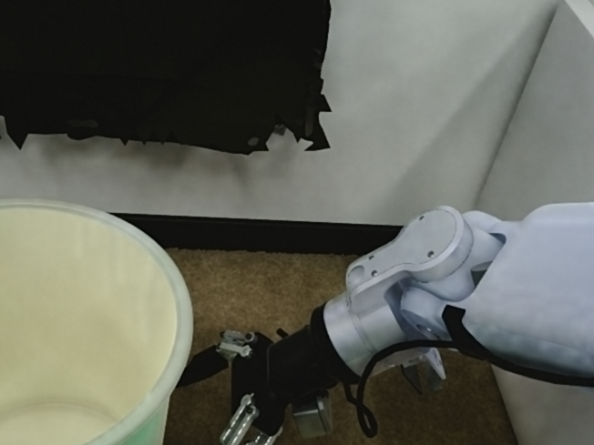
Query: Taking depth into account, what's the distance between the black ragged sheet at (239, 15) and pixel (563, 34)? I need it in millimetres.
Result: Approx. 340 mm
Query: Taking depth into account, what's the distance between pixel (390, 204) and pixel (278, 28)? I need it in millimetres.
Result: Approx. 354 mm
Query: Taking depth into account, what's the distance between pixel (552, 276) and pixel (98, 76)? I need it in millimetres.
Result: Approx. 488 mm
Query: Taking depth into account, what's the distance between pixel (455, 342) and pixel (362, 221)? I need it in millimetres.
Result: Approx. 489 mm
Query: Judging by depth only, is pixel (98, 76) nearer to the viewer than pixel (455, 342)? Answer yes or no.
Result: No
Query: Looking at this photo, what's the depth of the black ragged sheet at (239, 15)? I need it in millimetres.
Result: Approx. 680 mm
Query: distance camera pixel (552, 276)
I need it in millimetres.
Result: Approx. 408 mm
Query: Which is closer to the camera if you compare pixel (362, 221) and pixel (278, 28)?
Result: Pixel (278, 28)
